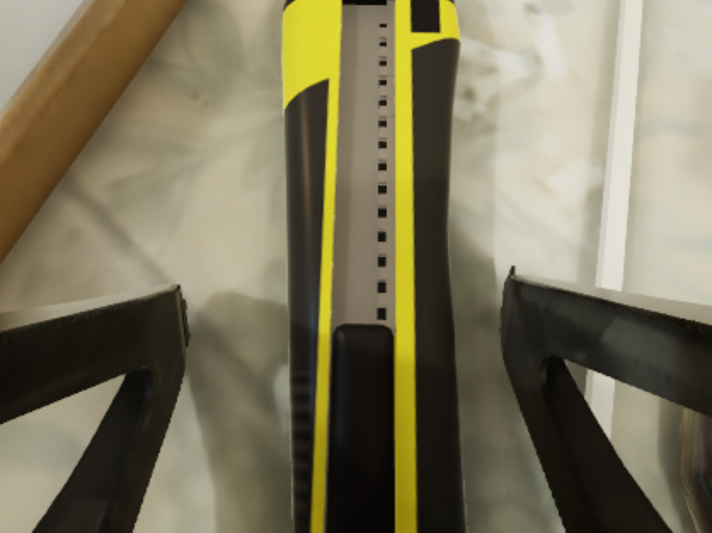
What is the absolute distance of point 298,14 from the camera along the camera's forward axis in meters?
0.094

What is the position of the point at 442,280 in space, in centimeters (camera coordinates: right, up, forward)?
(1.5, -0.2, 8.1)

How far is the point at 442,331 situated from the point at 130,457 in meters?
0.051

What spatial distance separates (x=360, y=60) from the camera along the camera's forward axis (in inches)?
3.75

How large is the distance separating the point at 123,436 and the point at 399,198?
58 mm

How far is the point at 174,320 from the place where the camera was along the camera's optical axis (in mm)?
82

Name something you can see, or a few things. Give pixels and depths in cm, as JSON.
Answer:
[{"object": "wooden framed white board", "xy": [0, 167], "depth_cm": 8.7}]

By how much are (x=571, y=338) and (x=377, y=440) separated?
0.104 feet

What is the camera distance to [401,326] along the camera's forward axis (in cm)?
7.9

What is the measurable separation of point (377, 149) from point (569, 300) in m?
0.044

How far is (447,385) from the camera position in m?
0.077

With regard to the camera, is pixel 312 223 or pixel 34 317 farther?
pixel 312 223

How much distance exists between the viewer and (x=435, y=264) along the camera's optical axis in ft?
0.268

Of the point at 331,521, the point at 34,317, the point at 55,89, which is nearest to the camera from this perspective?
the point at 34,317

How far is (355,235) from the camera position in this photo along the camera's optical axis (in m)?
0.086

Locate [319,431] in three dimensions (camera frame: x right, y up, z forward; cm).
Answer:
(-0.6, -2.6, 7.5)

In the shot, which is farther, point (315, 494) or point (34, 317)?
point (315, 494)

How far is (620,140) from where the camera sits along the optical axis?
102 mm
